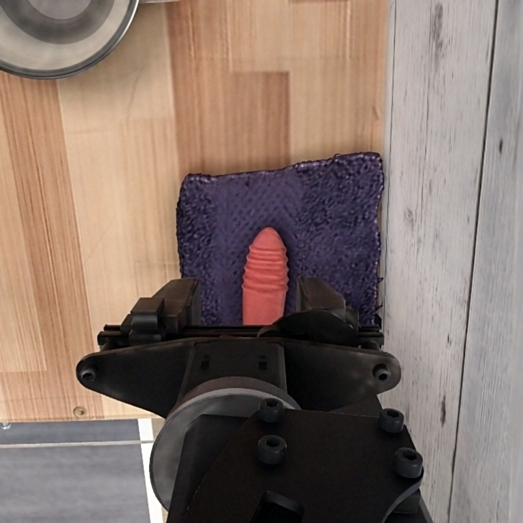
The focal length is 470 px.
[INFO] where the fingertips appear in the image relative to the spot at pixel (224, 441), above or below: Above
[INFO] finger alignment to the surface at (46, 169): 110 mm left; 50 mm up
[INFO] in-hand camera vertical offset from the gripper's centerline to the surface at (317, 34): 118 mm up
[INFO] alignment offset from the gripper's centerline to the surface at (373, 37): 64 mm right; 116 mm up
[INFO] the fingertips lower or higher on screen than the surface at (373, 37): Lower
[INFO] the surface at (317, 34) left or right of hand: Right
